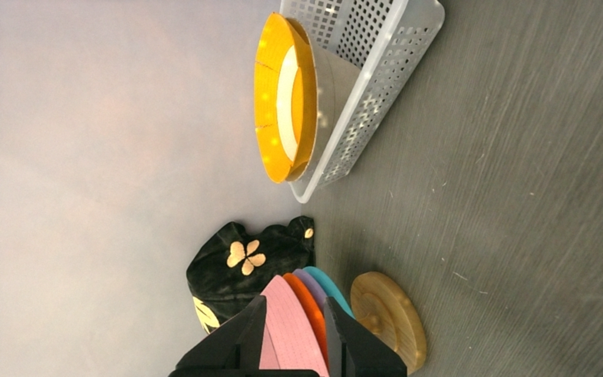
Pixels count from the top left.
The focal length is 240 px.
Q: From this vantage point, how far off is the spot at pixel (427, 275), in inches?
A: The spot at pixel (427, 275) sits 12.9 in from the camera.
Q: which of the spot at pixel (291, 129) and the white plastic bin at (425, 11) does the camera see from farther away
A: Looking at the spot at pixel (291, 129) and the white plastic bin at (425, 11), the one further back is the spot at pixel (291, 129).
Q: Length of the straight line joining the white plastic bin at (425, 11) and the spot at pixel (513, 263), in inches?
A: From the white plastic bin at (425, 11) to the spot at pixel (513, 263) it is 10.1 in.
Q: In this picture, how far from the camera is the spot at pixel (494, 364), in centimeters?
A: From the lens, the spot at pixel (494, 364) is about 26.3 cm away.
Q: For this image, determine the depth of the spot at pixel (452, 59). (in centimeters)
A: The camera sees the spot at pixel (452, 59) at a depth of 26.2 cm.
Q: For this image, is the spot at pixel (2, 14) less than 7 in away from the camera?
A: no
